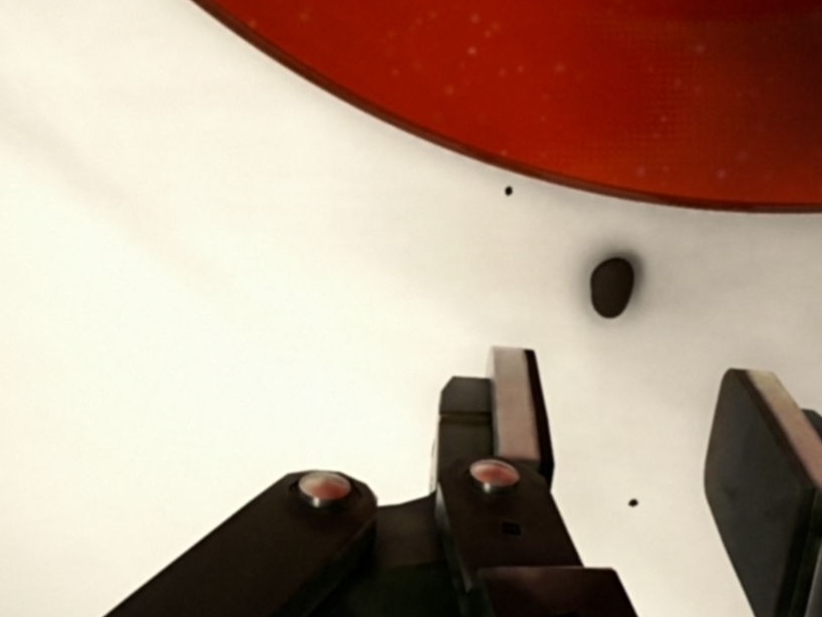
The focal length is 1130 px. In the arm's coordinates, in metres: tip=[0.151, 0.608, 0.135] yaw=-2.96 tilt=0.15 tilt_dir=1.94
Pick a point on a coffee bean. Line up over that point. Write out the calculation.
Coffee bean: pixel (607, 293)
Where the gripper would land: (581, 275)
Error right in the picture ≈ 0.004 m
Error up in the picture ≈ -0.001 m
Picture right, in the arm's axes = (cos(yaw), sin(yaw)) = (cos(-2.96), sin(-2.96)) = (-0.984, -0.181)
Picture up, in the arm's axes = (-sin(yaw), cos(yaw)) = (0.181, -0.984)
Move = error right × picture right + error up × picture up = 0.004 × (-0.984, -0.181) + (-0.001) × (0.181, -0.984) = (-0.004, 0.000) m
Target = tip + move = (0.151, 0.608) + (-0.004, 0.000) = (0.147, 0.608) m
Distance to move = √((-0.004)² + 0.000²) = 0.004 m
Lined up already (within 0.02 m)? 0.004 < 0.02, so yes
